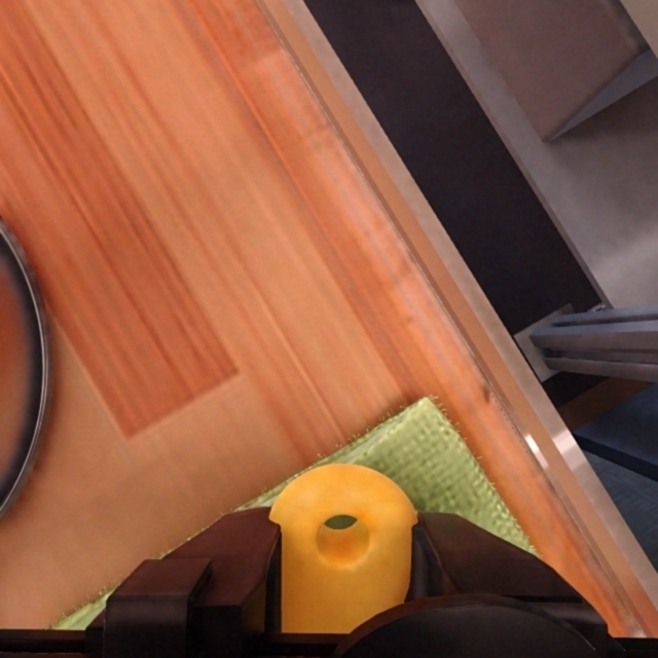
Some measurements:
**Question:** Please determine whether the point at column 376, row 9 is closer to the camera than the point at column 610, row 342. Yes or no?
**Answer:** no

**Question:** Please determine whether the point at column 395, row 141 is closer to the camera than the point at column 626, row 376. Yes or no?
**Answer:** no

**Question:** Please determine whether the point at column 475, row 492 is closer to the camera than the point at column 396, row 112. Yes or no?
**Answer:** yes

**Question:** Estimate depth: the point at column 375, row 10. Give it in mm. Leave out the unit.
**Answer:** 671

